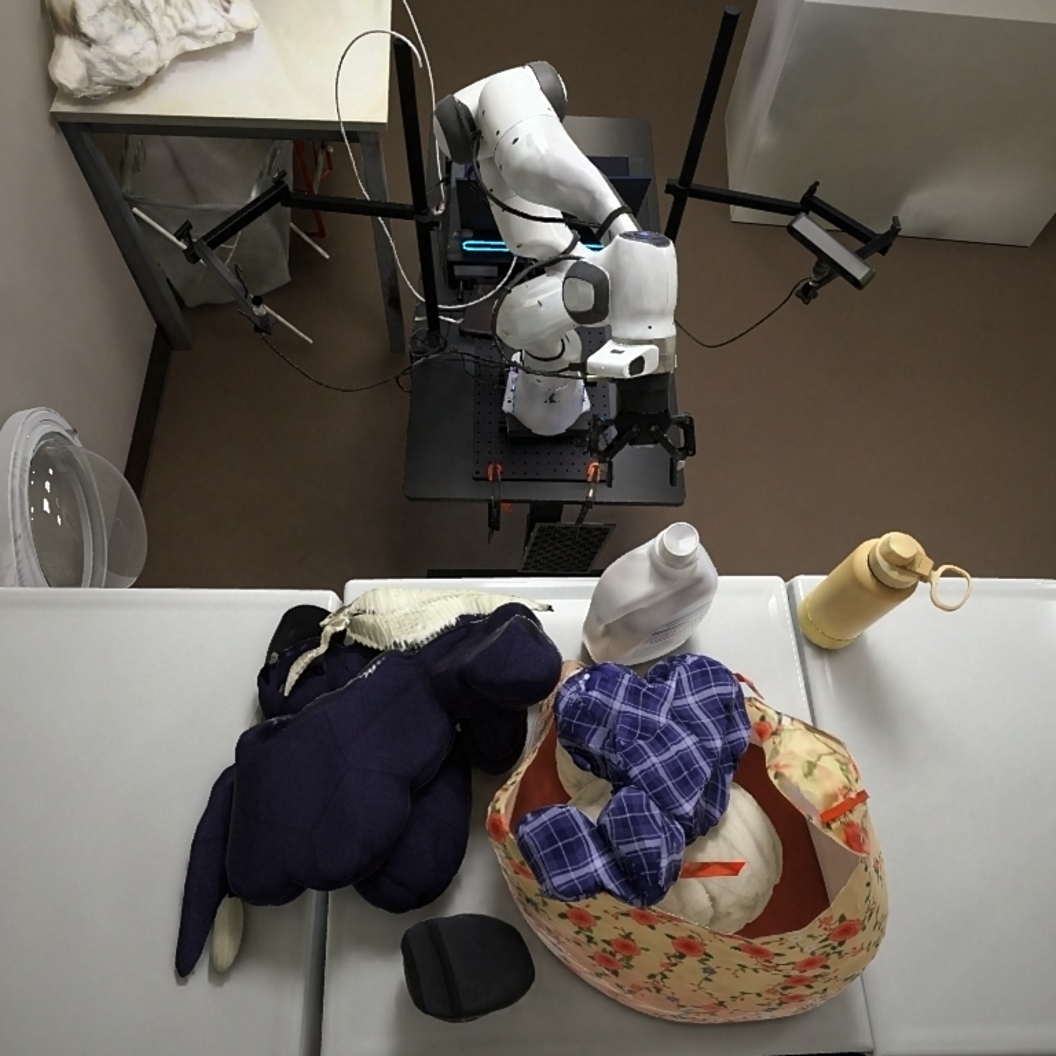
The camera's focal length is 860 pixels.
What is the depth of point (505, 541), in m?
2.63
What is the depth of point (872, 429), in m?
2.88
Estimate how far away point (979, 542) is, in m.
2.71
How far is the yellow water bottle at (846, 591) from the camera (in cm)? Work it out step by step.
Actual span ≈ 8.8 cm
Edges: (830, 574), (875, 622)
Apparent span = √((875 - 830)² + (622 - 574)²) = 66 px
Depth = focal length × actual span / apparent span = 860 × 8.8 / 66 = 114.7 cm
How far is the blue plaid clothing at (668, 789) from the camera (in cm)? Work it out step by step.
Actual span ≈ 18.8 cm
Edges: (572, 760), (727, 807)
Apparent span = √((727 - 572)² + (807 - 760)²) = 162 px
Depth = focal length × actual span / apparent span = 860 × 18.8 / 162 = 99.8 cm
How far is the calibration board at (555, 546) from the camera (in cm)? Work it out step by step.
Actual span ≈ 19.3 cm
Edges: (526, 546), (603, 548)
Apparent span = √((603 - 526)² + (548 - 546)²) = 77 px
Depth = focal length × actual span / apparent span = 860 × 19.3 / 77 = 215.6 cm
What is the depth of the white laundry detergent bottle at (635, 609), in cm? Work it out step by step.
Actual span ≈ 21.0 cm
Edges: (584, 641), (712, 563)
Apparent span = √((712 - 584)² + (641 - 563)²) = 150 px
Depth = focal length × actual span / apparent span = 860 × 21.0 / 150 = 120.4 cm
